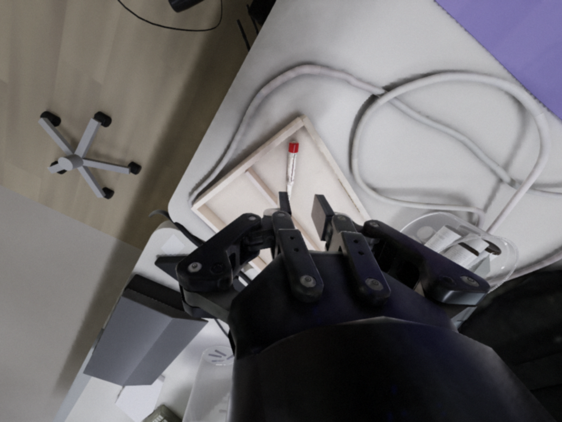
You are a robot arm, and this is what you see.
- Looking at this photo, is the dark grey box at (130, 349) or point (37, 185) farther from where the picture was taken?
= point (37, 185)
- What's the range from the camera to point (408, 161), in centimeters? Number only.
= 27.5
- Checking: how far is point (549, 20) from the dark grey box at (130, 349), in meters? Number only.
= 0.710
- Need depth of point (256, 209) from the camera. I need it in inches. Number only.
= 11.5
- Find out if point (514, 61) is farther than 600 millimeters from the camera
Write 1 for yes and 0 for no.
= 0
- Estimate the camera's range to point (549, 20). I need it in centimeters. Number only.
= 21.5
